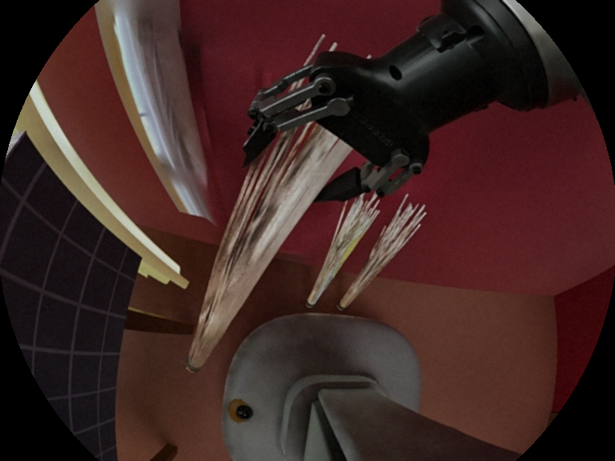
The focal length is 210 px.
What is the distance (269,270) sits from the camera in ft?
2.575

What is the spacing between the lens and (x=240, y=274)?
21.1 cm

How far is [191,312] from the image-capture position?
2.149 ft

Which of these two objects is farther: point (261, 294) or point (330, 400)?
point (261, 294)

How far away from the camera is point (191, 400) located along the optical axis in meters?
0.501

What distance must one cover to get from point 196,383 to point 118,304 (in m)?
0.618

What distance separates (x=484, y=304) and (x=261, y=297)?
3.918ft

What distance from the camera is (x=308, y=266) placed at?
0.820 m

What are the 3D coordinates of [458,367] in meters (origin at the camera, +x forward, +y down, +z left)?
(0.691, 0.654, -0.719)

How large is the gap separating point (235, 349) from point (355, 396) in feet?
1.605

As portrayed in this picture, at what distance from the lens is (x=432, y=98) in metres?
0.068

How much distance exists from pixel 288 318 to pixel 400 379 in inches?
13.71

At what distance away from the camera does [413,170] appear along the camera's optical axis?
11.9 centimetres

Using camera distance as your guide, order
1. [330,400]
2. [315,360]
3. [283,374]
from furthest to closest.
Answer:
[315,360], [283,374], [330,400]

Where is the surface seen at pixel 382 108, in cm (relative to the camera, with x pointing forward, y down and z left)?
(9.2, -6.2, -3.8)

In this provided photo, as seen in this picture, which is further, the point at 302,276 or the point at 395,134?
the point at 302,276

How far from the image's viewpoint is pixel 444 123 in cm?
8.1

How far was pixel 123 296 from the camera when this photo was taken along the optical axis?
0.167 metres

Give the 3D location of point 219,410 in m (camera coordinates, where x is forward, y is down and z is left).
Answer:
(0.506, 0.621, 0.304)

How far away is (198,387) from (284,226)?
2.400 feet

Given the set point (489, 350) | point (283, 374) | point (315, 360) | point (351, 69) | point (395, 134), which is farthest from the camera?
point (489, 350)

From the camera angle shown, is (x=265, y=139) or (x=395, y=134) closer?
(x=395, y=134)

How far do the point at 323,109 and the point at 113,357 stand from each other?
297mm
